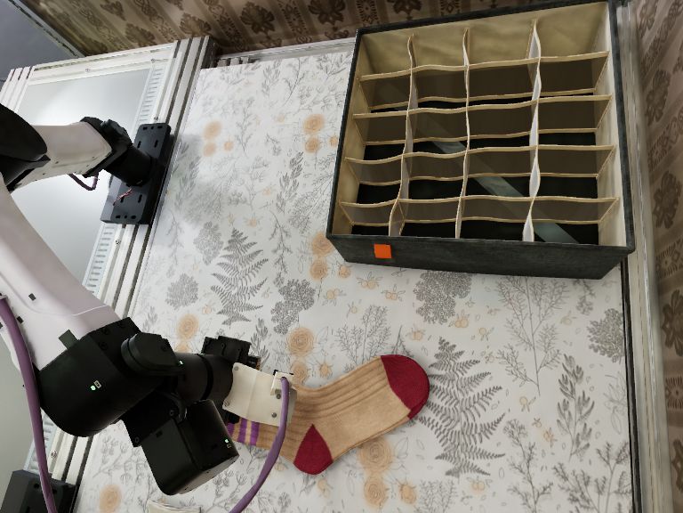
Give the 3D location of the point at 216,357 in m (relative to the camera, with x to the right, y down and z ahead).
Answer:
(-0.142, 0.115, 0.457)

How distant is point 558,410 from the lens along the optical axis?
45.4cm

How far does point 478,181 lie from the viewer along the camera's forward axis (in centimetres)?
56.0

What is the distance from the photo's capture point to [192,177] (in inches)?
28.51

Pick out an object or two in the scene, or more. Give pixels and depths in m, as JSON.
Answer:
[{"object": "striped sock", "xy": [395, 388], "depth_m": 0.501}, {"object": "dark grey storage box", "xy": [530, 156], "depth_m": 0.486}]

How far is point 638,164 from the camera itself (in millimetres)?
527

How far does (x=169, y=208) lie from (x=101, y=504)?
0.466 m

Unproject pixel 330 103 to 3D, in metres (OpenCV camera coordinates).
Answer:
(-0.019, -0.258, 0.681)

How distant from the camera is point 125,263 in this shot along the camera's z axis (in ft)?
2.360

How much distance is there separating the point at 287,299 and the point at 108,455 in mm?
360

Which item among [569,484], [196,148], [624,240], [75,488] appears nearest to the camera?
[624,240]

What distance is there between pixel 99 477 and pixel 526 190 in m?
0.740

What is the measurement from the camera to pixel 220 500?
0.536 meters

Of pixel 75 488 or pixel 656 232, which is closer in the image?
pixel 656 232

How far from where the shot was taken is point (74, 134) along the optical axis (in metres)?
0.536

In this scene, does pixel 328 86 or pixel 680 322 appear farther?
pixel 328 86

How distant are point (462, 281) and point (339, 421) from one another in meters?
0.240

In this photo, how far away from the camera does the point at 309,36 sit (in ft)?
2.604
